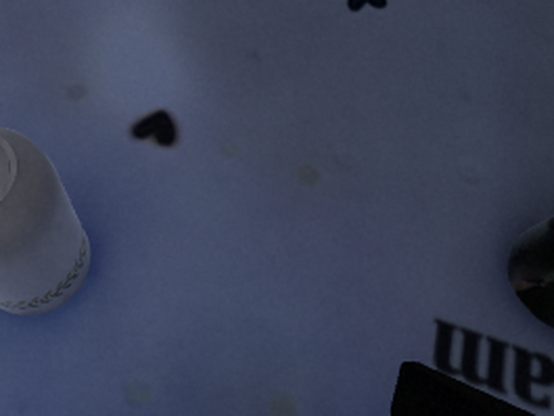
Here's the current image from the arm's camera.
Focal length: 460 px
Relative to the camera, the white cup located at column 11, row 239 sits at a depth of 14.5 centimetres.
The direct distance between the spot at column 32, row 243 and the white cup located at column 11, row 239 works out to 1.0 centimetres.
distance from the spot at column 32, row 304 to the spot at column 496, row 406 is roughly 19.5 centimetres
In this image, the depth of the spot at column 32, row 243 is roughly 15.5 centimetres.
